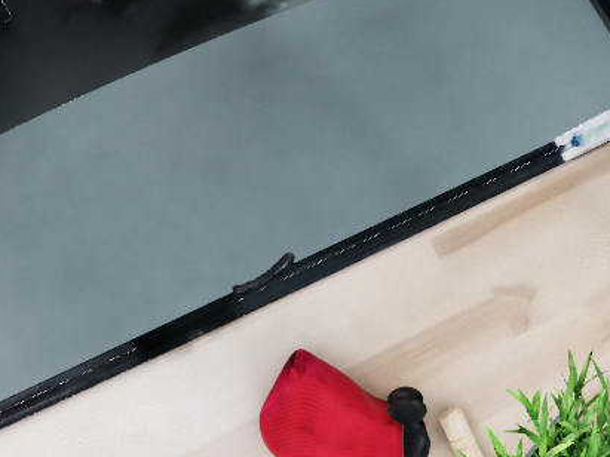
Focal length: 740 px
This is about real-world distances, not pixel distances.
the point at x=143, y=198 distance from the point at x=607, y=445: 1.20 m
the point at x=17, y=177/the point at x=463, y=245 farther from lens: the point at x=17, y=177
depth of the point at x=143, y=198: 1.41 m
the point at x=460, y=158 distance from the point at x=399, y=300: 1.01 m
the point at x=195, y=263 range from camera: 1.39 m
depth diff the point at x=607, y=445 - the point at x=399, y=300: -0.20 m
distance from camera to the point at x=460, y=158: 1.47 m
